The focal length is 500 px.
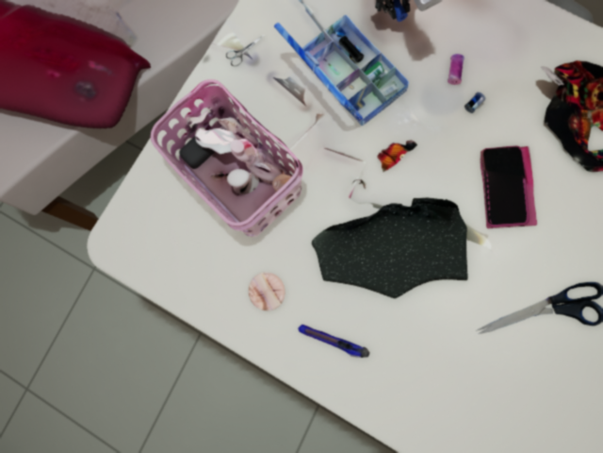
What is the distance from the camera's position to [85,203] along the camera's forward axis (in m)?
1.828

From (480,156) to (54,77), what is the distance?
103.1 centimetres

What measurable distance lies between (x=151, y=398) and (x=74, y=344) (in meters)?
0.332

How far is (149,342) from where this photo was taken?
5.558ft

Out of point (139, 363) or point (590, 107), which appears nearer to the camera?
point (590, 107)

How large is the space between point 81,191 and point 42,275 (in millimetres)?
329

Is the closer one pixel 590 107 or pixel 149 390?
pixel 590 107

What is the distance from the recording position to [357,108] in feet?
3.209

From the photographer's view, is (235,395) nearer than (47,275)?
Yes

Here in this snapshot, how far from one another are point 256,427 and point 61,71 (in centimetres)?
117.9

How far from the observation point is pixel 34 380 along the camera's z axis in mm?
1705

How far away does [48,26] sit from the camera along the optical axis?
130.6 cm

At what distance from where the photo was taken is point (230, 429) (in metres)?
1.606

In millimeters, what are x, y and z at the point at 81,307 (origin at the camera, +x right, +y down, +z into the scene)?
(-768, 281, 1745)

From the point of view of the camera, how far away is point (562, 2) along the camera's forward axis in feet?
4.920

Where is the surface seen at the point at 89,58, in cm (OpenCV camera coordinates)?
(-53.5, -42.3, 126.3)

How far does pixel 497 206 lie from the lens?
2.943ft
